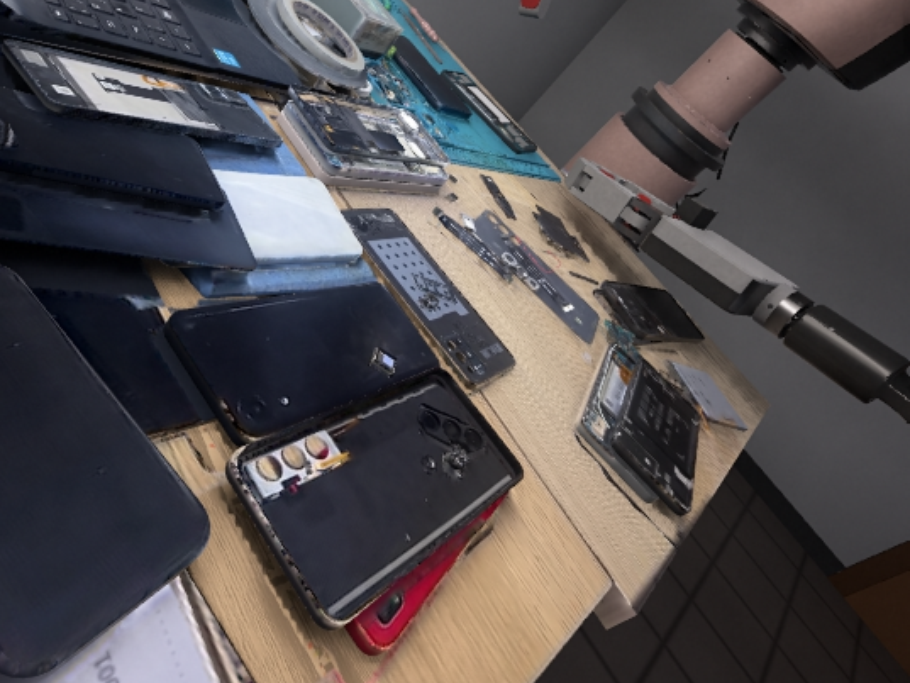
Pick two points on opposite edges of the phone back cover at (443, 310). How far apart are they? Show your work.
Physical size: about 16.3 cm
Endpoints: (362, 208), (496, 376)
Size in pixels = sqrt((496 - 362)^2 + (376 - 208)^2) = 215 px
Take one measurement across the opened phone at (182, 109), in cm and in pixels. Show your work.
Physical size: about 16.8 cm
Endpoints: (18, 72), (275, 131)
Size in pixels = sqrt((275 - 18)^2 + (131 - 72)^2) = 264 px
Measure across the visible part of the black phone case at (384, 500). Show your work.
Physical size: about 8.1 cm
Endpoints: (317, 415), (428, 556)
Size in pixels = sqrt((428 - 317)^2 + (556 - 415)^2) = 179 px
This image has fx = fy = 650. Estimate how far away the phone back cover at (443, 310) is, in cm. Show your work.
Depth = focal length * physical size / size in pixels = 650 * 16.3 / 215 = 49.3 cm
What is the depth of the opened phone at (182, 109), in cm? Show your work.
Depth = focal length * physical size / size in pixels = 650 * 16.8 / 264 = 41.4 cm
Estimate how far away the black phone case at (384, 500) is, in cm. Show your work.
Depth = focal length * physical size / size in pixels = 650 * 8.1 / 179 = 29.4 cm
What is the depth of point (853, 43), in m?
0.74
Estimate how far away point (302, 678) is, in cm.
24.4
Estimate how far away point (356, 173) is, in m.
0.51
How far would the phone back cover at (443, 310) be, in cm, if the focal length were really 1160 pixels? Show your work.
Depth = focal length * physical size / size in pixels = 1160 * 16.3 / 215 = 87.9 cm
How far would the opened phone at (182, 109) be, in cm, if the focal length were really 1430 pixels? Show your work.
Depth = focal length * physical size / size in pixels = 1430 * 16.8 / 264 = 91.0 cm
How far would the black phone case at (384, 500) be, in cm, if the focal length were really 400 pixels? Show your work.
Depth = focal length * physical size / size in pixels = 400 * 8.1 / 179 = 18.1 cm
